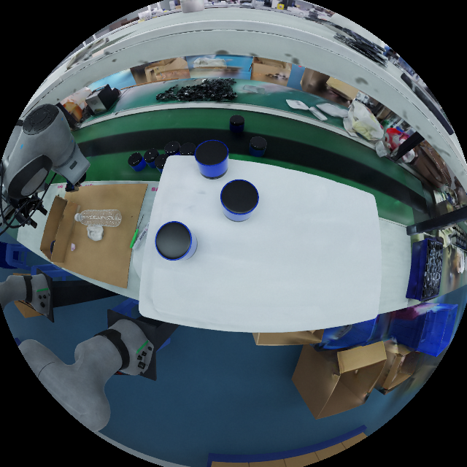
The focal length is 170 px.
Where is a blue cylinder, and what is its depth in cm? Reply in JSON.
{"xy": [182, 240], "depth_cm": 23.6}
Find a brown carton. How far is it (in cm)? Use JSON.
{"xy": [64, 218], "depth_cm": 42.3}
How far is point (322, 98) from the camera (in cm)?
66.4
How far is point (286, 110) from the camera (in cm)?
61.7
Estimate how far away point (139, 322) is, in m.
0.418
